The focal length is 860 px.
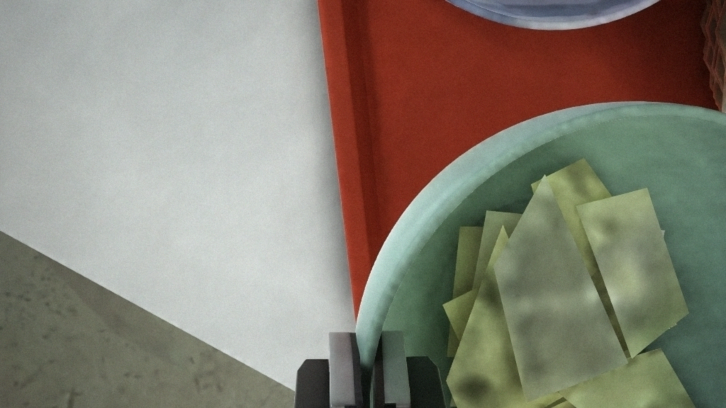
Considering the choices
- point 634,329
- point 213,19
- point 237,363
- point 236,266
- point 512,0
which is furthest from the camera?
point 237,363

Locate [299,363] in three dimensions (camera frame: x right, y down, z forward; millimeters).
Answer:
(-26, 66, 354)

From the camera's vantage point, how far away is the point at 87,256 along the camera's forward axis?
320 millimetres

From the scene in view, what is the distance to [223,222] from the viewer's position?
33.0 cm

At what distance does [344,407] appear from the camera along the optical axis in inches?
6.06

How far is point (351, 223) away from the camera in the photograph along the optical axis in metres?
0.327

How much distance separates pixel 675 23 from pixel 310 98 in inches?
6.02

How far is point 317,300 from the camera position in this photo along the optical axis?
348mm

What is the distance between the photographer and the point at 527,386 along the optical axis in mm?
206

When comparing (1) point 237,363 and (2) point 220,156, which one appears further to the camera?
(1) point 237,363

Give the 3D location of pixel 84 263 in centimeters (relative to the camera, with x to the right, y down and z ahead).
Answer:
(-10.4, 2.2, 32.1)

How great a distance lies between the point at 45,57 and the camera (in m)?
0.298

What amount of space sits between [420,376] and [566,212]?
0.051 m

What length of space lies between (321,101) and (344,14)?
3.6 centimetres

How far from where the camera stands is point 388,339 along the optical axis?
18.2cm

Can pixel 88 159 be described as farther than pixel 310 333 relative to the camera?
No

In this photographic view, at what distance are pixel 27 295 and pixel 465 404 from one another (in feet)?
3.704
